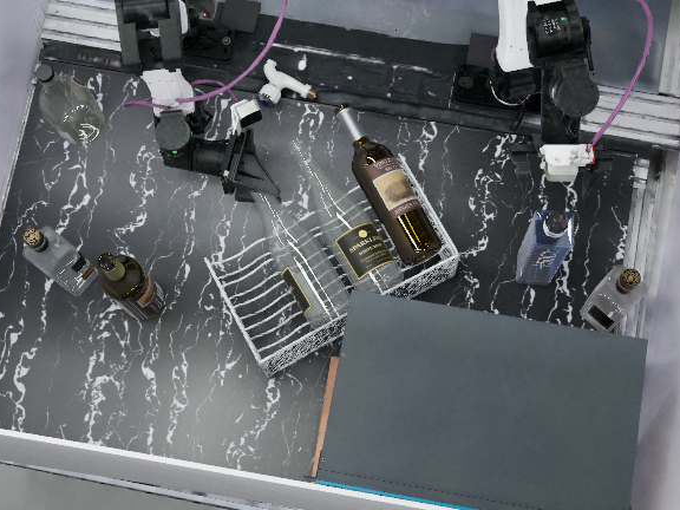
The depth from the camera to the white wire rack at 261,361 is 6.3 feet.
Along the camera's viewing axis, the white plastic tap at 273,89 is 7.1 feet out.
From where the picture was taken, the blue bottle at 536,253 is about 6.1 feet away.
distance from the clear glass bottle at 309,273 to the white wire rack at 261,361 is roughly 0.5 feet
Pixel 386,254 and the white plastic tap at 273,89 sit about 1.4 feet from each other.
